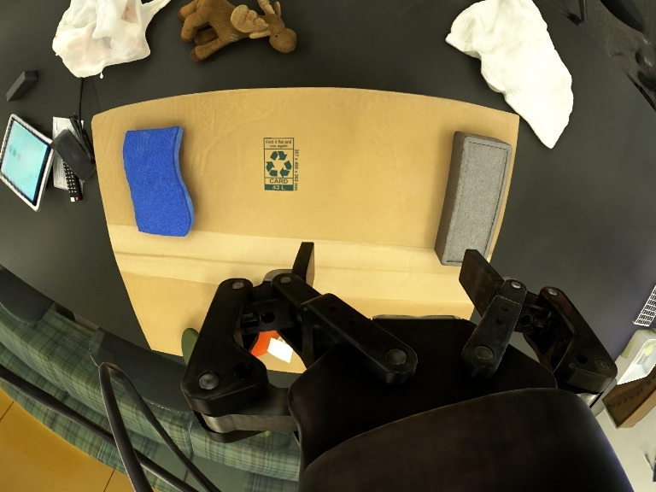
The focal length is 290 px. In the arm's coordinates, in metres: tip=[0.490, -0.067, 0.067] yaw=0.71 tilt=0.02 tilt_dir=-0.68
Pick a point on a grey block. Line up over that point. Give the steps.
Grey block: pixel (471, 183)
Going straight down, the gripper lands at: (371, 195)
Error right in the picture ≈ 0.087 m
Error up in the picture ≈ 0.026 m
Picture right, in the arm's axes = (cos(yaw), sin(yaw)) = (cos(0.71), sin(0.71)) = (0.758, 0.652)
Picture up, in the arm's axes = (-sin(yaw), cos(yaw)) = (-0.652, 0.758)
Move = error right × picture right + error up × picture up = 0.087 × (0.758, 0.652) + 0.026 × (-0.652, 0.758) = (0.049, 0.076) m
New position = tip + move = (0.490, -0.067) + (0.049, 0.076) = (0.539, 0.009) m
Length of the move = √(0.049² + 0.076²) = 0.090 m
Lined up before moving (within 0.02 m)? 0.090 ≥ 0.02, so no
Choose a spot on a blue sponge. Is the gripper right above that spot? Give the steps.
Blue sponge: pixel (153, 163)
Going straight down, the gripper lands at: (371, 195)
Error right in the picture ≈ -0.214 m
Error up in the picture ≈ 0.038 m
Picture right, in the arm's axes = (cos(yaw), sin(yaw)) = (cos(0.71), sin(0.71)) = (0.758, 0.652)
Picture up, in the arm's axes = (-sin(yaw), cos(yaw)) = (-0.652, 0.758)
Move = error right × picture right + error up × picture up = -0.214 × (0.758, 0.652) + 0.038 × (-0.652, 0.758) = (-0.187, -0.111) m
New position = tip + move = (0.490, -0.067) + (-0.187, -0.111) = (0.303, -0.178) m
Length of the move = √((-0.187)² + (-0.111)²) = 0.217 m
Lined up (within 0.02 m)? 0.217 ≥ 0.02, so no
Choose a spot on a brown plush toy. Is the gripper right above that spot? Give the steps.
Brown plush toy: pixel (241, 21)
Going straight down, the gripper lands at: (371, 195)
Error right in the picture ≈ -0.188 m
Error up in the picture ≈ 0.231 m
Picture right, in the arm's axes = (cos(yaw), sin(yaw)) = (cos(0.71), sin(0.71)) = (0.758, 0.652)
Picture up, in the arm's axes = (-sin(yaw), cos(yaw)) = (-0.652, 0.758)
Move = error right × picture right + error up × picture up = -0.188 × (0.758, 0.652) + 0.231 × (-0.652, 0.758) = (-0.293, 0.053) m
New position = tip + move = (0.490, -0.067) + (-0.293, 0.053) = (0.197, -0.014) m
Length of the move = √((-0.293)² + 0.053²) = 0.298 m
Lined up (within 0.02 m)? 0.298 ≥ 0.02, so no
